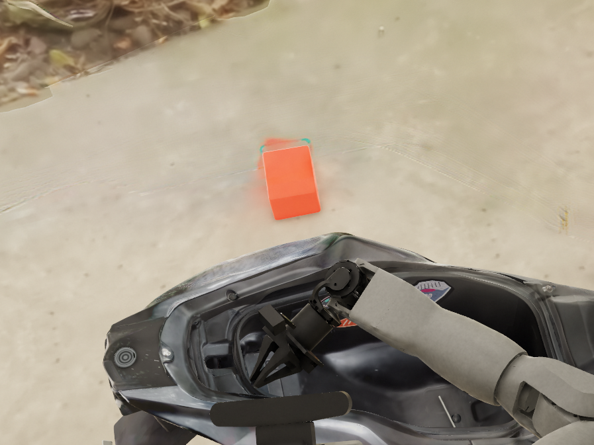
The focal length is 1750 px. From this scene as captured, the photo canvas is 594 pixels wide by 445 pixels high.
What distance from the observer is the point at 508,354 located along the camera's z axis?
103.79 inches

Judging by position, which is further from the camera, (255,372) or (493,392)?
(255,372)

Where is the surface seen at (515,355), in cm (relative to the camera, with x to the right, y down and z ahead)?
(32.9, 20.1, 263.7)

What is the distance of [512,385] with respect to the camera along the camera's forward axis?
2.61 metres

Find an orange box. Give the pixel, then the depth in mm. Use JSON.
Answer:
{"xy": [299, 183], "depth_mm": 4153}

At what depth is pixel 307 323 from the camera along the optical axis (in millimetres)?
2791

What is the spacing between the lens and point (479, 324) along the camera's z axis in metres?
2.69

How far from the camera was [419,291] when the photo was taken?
8.938ft

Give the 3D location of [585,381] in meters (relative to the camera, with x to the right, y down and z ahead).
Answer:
(0.427, 0.235, 2.585)

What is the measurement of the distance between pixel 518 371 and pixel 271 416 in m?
0.57

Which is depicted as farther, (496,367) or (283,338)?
(283,338)

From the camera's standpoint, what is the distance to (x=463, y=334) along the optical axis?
2.67m

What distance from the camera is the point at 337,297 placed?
2.78 m

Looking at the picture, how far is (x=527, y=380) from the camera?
2.60 metres

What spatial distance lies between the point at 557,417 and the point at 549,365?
88mm

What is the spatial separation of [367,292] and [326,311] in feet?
0.33

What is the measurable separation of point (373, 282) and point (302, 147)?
147.9cm
